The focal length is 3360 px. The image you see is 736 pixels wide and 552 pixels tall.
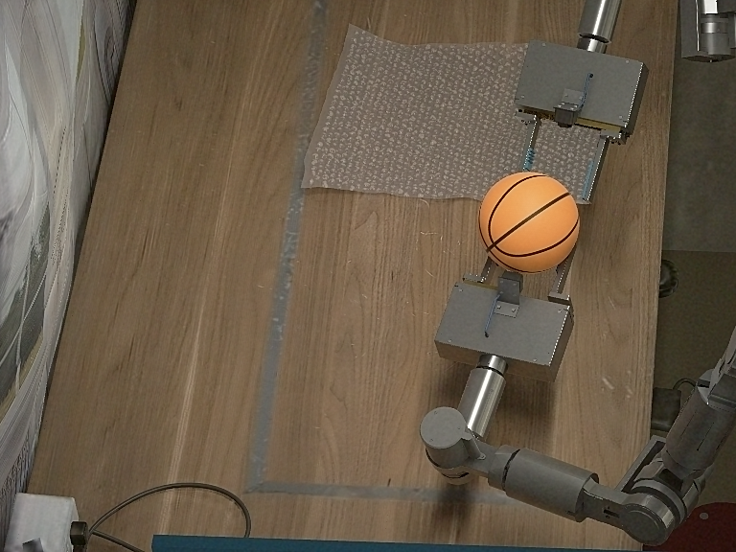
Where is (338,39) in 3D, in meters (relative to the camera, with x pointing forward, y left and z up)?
(4.603, 0.040, 0.324)

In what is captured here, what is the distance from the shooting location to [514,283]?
12.922 ft

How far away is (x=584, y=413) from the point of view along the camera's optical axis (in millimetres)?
4085

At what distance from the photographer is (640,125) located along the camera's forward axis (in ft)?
14.577

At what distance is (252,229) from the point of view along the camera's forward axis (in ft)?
14.269

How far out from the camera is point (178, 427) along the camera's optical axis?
13.484ft

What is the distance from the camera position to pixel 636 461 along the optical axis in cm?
381.3

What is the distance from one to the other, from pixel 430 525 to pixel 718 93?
4.777 feet

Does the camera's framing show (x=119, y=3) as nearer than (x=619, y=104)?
No

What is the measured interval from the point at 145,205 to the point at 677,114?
3.868 feet

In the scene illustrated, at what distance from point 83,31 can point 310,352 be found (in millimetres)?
539

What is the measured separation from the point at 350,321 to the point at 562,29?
24.10 inches

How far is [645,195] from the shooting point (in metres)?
4.348

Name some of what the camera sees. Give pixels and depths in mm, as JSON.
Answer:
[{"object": "white box", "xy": [53, 524], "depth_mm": 3954}, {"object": "orange ball", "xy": [537, 205], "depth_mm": 3913}]

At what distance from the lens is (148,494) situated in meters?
4.033

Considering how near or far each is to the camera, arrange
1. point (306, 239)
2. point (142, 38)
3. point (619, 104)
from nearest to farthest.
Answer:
1. point (619, 104)
2. point (306, 239)
3. point (142, 38)

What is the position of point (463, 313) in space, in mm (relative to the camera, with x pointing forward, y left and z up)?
(3965, -113, -45)

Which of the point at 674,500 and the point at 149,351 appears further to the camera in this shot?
the point at 149,351
